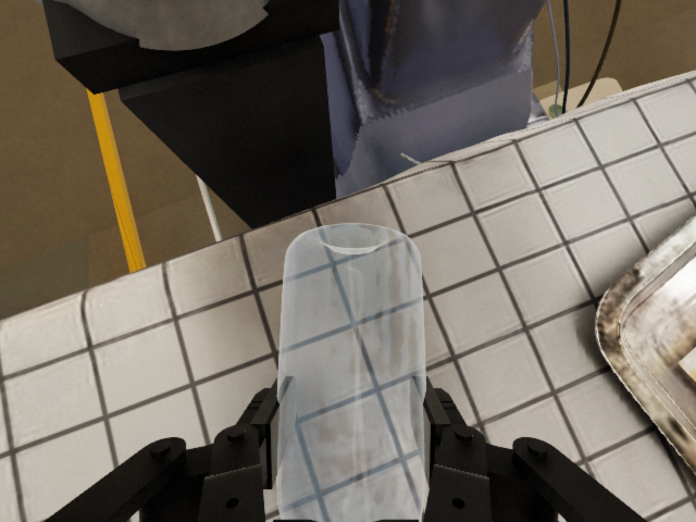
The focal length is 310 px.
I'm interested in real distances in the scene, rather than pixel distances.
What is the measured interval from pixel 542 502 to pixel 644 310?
16.5cm

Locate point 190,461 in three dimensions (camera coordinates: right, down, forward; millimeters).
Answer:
(-44, 56, 90)

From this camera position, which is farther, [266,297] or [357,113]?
[357,113]

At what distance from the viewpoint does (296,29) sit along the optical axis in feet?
0.699

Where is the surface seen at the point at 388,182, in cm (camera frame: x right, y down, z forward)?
(2.7, -5.1, 20.1)

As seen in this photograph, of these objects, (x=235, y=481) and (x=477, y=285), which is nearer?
(x=235, y=481)

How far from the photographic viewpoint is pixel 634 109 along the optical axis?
21.0cm

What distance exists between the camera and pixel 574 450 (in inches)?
6.66

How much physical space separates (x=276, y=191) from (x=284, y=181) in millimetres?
26

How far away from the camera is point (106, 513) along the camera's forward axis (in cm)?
6.8

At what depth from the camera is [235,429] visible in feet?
0.307

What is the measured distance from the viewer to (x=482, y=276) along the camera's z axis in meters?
0.188

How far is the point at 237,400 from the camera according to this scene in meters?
0.174

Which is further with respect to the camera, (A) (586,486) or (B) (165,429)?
(B) (165,429)

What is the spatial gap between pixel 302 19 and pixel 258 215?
284 millimetres

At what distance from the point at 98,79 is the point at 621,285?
337 mm

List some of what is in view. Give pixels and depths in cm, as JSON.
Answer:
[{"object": "clear plastic bottle", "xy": [330, 340], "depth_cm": 10.2}]

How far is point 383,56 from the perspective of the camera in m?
0.309
